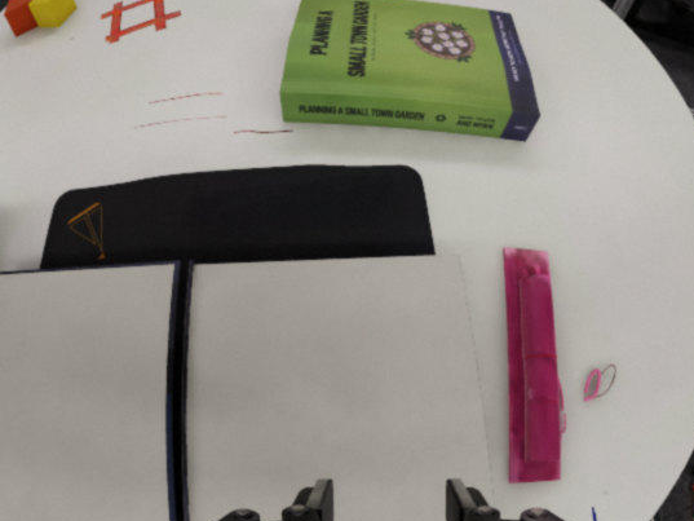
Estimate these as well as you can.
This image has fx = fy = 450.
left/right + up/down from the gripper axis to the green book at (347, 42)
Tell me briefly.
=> Jog 39 millimeters left and 355 millimeters up.
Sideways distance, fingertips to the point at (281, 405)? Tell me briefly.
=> Looks like 68 millimeters left.
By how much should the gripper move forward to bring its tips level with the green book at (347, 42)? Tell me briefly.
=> Around 187 millimeters to go.
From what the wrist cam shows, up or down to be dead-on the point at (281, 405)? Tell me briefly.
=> Go up to aim at the point at (281, 405).
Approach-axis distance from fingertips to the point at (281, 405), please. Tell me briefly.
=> Roughly 87 millimeters.
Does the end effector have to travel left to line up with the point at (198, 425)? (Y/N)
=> Y
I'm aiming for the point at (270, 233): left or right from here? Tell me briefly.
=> Left!
